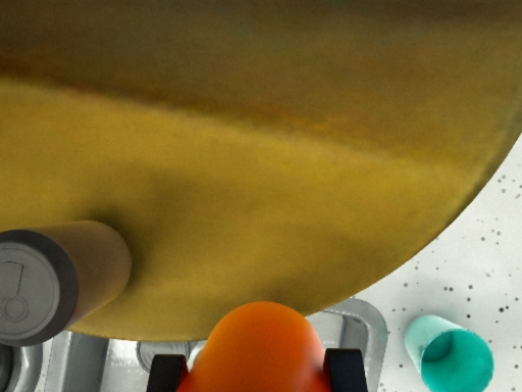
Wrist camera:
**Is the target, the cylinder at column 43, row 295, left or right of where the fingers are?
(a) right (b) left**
b

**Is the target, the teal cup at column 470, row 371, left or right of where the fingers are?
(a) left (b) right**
b

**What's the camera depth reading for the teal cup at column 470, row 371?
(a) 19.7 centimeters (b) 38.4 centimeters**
b

